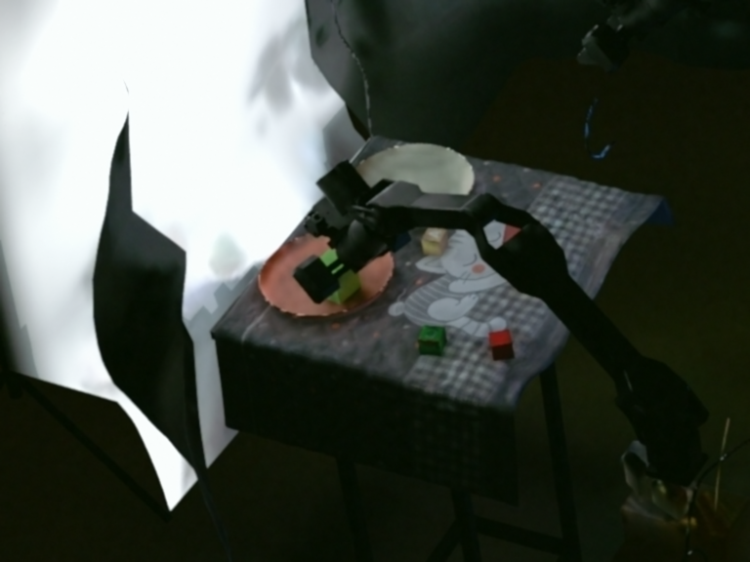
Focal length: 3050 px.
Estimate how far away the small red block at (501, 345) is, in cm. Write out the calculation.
Real span ~ 4.1 cm
Edges: (499, 330), (503, 359)
Span in pixels = sqrt((503 - 499)**2 + (359 - 330)**2) = 29 px
Depth = focal length * real span / span in pixels = 3050 * 4.1 / 29 = 431.2 cm
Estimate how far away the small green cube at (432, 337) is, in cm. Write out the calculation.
Real span ~ 4.1 cm
Edges: (431, 354), (433, 325)
Span in pixels = sqrt((433 - 431)**2 + (354 - 325)**2) = 29 px
Depth = focal length * real span / span in pixels = 3050 * 4.1 / 29 = 431.2 cm
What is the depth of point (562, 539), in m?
4.97
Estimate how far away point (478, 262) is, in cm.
444.7
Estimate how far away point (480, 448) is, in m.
4.25
